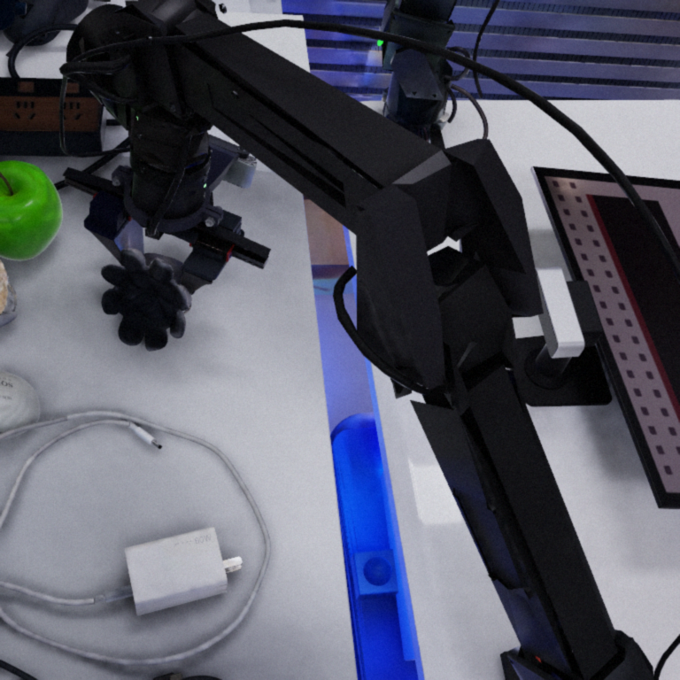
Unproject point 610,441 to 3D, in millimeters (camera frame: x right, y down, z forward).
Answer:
(236, 88, 770)

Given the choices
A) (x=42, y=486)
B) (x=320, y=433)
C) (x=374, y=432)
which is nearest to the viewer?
(x=42, y=486)

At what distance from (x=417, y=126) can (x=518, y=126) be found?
129 millimetres

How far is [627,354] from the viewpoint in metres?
0.733

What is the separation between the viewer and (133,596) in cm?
64.8

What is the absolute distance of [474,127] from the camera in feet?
3.122

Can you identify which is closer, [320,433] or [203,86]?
[203,86]

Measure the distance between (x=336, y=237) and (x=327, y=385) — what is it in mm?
283

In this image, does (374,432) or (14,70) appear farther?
(374,432)

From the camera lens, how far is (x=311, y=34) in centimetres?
145.7

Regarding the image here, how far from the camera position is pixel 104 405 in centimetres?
72.5

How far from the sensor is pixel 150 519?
680mm

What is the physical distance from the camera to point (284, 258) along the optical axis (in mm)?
828

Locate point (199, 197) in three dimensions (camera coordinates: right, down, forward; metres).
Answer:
(-0.104, -0.106, 0.652)

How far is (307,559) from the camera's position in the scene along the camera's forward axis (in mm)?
681

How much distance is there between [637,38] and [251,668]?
4.393ft

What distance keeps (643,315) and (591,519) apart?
179 millimetres

